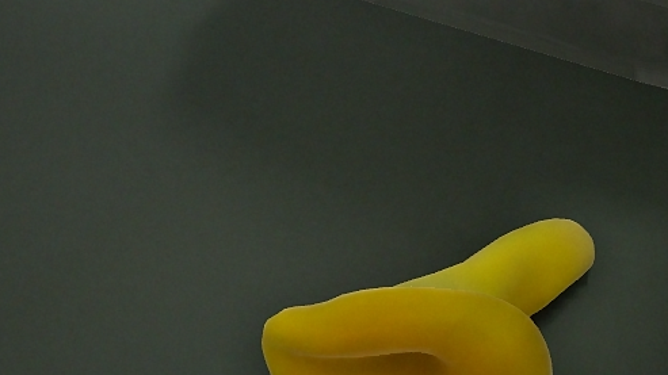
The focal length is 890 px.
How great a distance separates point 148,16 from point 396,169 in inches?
3.04

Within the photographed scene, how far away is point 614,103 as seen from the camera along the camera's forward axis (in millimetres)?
199

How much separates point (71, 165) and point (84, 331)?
4.1cm

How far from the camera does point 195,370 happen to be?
0.516ft

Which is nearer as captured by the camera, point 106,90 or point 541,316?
point 541,316

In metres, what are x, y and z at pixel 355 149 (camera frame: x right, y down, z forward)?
(0.005, -0.008, 0.191)

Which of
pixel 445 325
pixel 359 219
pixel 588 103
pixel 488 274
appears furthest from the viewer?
pixel 588 103

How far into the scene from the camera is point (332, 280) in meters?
0.17

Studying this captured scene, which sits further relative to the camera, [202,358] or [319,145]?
[319,145]

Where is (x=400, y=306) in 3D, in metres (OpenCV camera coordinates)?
(0.010, 0.017, 0.129)

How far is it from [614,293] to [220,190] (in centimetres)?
8.1

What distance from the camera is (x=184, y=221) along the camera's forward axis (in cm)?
17.9

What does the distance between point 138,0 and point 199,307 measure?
0.309ft

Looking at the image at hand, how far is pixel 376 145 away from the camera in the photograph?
0.19m

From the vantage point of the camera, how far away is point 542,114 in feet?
0.65

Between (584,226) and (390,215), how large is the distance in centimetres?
3.9

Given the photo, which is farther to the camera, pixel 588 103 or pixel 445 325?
pixel 588 103

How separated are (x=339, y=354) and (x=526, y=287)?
38 millimetres

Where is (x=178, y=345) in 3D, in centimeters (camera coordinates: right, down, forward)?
(-2.8, 2.8, 16.1)

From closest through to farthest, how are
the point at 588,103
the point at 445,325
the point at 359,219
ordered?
the point at 445,325 < the point at 359,219 < the point at 588,103

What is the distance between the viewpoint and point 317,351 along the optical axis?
13.6 centimetres

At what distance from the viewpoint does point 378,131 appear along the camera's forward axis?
19.5cm

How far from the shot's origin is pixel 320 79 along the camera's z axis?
20.6 cm
